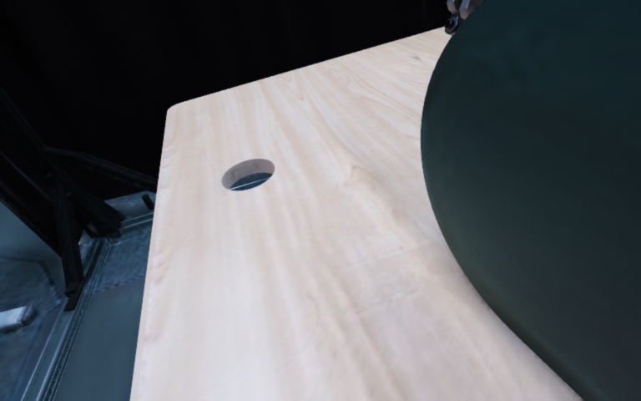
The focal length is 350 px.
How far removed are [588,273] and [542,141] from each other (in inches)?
1.86

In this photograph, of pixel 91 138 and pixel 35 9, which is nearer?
pixel 35 9

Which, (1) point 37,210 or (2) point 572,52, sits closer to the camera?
(2) point 572,52

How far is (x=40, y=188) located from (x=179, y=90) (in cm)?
61.1

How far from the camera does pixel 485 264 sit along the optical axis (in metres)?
0.17

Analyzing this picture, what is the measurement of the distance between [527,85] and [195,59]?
1432 millimetres

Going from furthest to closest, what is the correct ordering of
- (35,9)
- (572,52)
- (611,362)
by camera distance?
1. (35,9)
2. (611,362)
3. (572,52)

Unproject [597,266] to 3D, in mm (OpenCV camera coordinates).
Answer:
(90, 21, 115)

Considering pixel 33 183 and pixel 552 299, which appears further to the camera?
pixel 33 183

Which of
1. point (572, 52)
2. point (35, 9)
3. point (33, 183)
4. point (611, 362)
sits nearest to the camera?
point (572, 52)

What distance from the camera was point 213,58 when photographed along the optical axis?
1.34 metres

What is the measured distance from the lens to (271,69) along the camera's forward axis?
1.45 meters

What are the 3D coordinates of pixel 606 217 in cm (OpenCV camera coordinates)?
(8.6, 0.5, 10.6)

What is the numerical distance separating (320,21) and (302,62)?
17.5 cm

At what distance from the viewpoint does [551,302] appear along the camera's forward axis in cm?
13.8

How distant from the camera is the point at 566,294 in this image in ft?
0.43

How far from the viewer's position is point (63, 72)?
1.26 m

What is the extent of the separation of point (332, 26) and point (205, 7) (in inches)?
20.71

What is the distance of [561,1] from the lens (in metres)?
0.10

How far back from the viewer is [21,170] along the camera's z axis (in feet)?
4.04

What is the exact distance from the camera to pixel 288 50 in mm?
1432

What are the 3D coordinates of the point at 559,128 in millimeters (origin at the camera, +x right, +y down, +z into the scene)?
(74, -22, 109)
